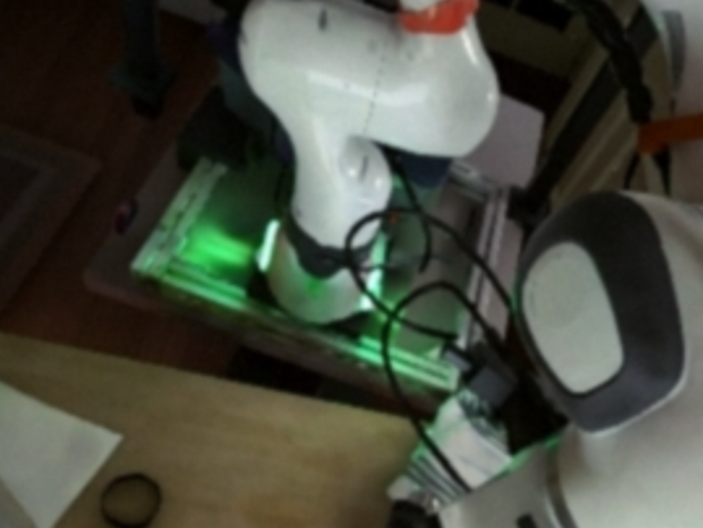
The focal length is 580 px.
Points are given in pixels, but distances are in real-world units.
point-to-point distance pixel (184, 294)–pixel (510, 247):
23.4 inches.
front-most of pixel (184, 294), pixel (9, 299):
Pixel (184, 294).
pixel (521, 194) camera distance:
46.6 inches.
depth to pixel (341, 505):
26.2 inches.
